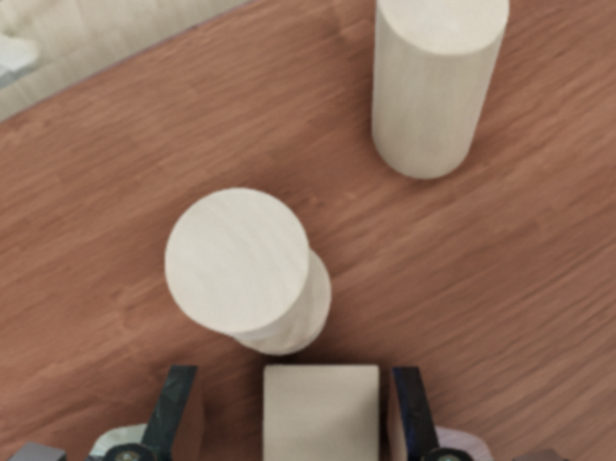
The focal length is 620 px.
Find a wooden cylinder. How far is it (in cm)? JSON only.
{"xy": [421, 44], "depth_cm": 13.4}
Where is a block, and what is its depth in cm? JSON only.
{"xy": [316, 411], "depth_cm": 15.0}
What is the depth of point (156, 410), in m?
0.13
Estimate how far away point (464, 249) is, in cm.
18.0
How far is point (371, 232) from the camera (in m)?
0.18
